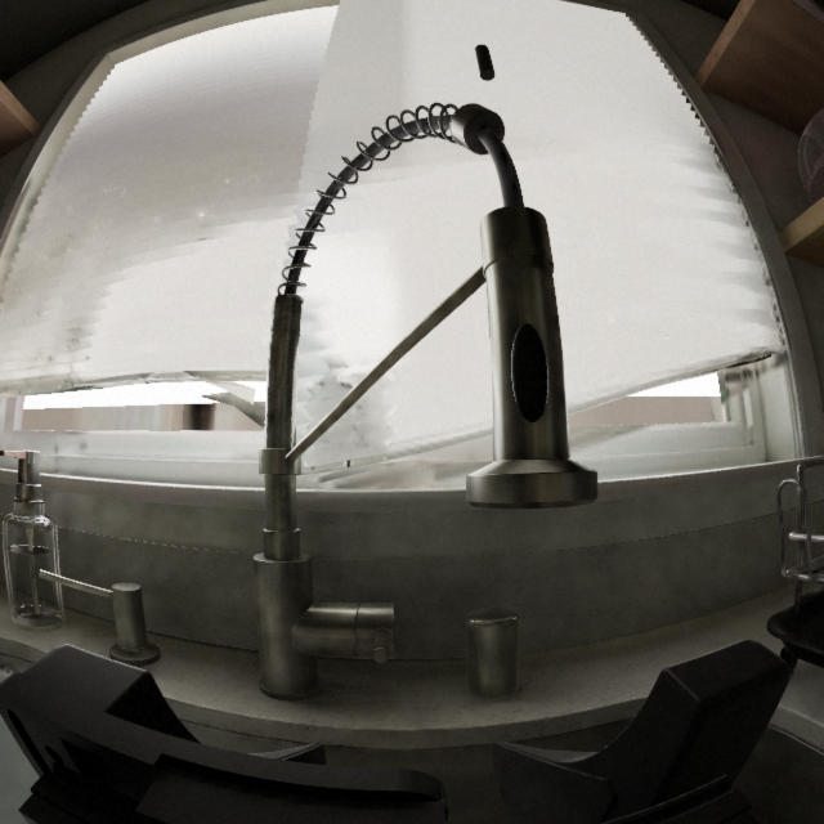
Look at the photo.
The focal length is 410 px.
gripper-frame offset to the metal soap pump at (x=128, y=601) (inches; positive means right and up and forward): (-9.8, -2.0, +6.4)
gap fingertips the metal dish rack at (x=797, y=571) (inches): 10.9
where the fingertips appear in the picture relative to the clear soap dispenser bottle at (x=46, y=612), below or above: below
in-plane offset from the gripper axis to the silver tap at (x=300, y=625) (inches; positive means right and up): (-3.1, -1.6)
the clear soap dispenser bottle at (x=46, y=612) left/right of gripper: left
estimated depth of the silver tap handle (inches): 10.6
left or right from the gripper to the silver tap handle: left
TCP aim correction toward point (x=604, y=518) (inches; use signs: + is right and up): (+7.8, +0.3)
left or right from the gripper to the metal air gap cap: right
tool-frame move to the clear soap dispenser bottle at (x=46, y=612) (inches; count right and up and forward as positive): (-14.9, -3.6, +6.2)
